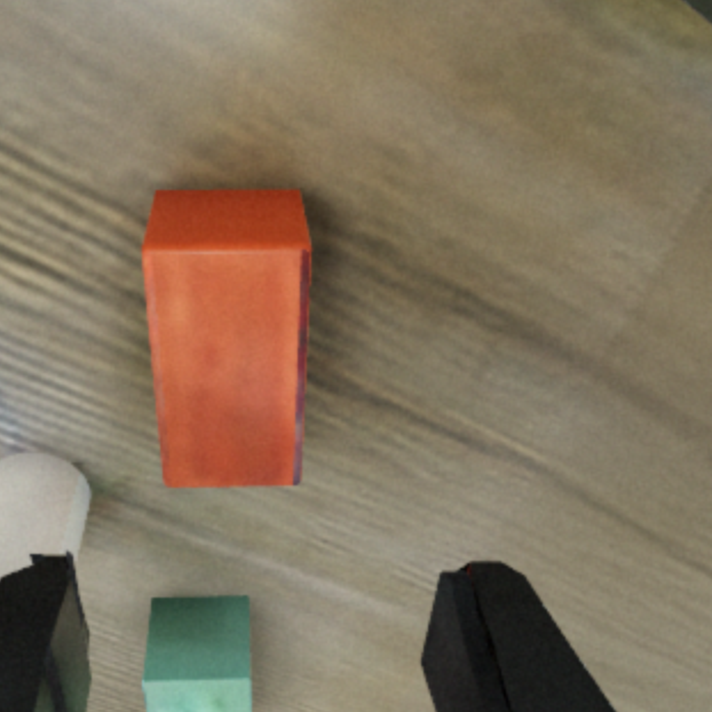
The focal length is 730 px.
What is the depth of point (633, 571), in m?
0.224
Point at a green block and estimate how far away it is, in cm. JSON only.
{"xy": [207, 708], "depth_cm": 20.9}
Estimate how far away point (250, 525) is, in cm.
21.0
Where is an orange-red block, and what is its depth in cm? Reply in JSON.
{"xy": [225, 388], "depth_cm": 14.7}
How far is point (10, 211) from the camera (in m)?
0.157
